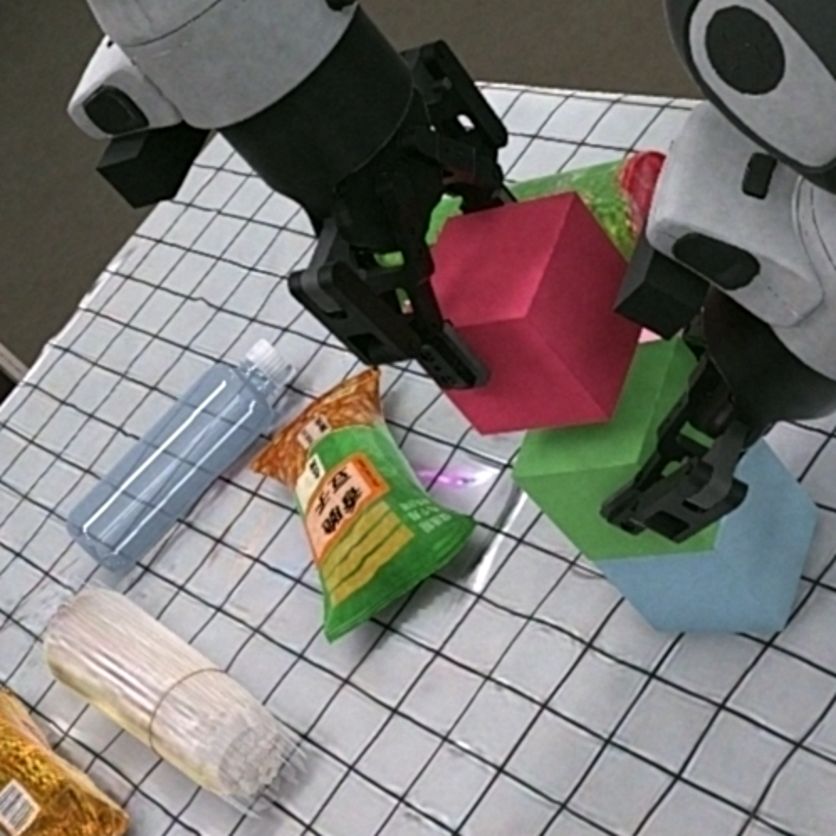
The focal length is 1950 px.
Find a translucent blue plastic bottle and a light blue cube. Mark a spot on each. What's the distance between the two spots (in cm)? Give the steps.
Translucent blue plastic bottle: at (109, 531), depth ≈ 125.2 cm
Light blue cube: at (690, 591), depth ≈ 91.7 cm
Offset across the image ≈ 31.3 cm
Depth offset = 125.2 - 91.7 = 33.5 cm
Total distance = √(offset across the image² + depth offset²) = √(31.3² + 33.5²) = 45.8 cm
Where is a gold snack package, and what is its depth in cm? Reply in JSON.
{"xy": [14, 761], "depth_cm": 114.7}
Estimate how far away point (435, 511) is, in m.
1.081
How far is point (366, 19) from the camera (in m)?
0.758
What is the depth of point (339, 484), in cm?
111.0
